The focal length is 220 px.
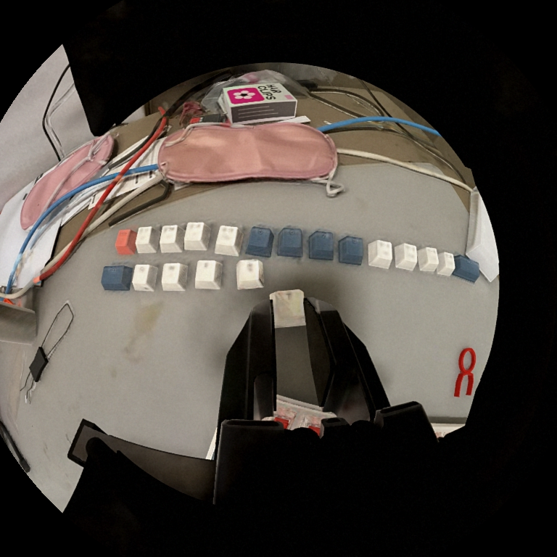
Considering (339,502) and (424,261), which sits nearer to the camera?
(339,502)

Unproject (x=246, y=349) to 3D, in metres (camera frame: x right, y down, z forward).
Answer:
(-0.010, 0.023, 0.070)

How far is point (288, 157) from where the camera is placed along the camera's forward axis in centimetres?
17.0

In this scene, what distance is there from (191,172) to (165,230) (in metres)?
0.06

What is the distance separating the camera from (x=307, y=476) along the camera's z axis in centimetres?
2.0

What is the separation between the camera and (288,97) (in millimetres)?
181

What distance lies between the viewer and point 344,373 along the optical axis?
0.187 feet

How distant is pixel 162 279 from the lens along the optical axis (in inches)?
5.31

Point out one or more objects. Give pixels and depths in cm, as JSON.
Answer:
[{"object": "black hex key", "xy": [143, 207], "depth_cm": 15.8}, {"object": "pink sleep mask", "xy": [252, 154], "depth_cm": 16.8}, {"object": "clear plastic bag", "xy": [296, 90], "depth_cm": 21.0}, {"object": "white keycap", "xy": [255, 278], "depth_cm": 13.9}, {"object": "black wire clip", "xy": [44, 361], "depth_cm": 10.8}]

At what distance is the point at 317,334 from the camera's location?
0.249ft

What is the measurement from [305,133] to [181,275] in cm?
17.4

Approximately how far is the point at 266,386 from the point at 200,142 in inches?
8.22

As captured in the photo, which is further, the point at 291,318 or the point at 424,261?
the point at 424,261

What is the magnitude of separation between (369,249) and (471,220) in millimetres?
157

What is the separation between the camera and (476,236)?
0.16 meters

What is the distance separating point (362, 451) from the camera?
2.3 cm

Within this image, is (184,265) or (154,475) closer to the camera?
(154,475)

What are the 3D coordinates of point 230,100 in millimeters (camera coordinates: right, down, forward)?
(-51, -188, 175)
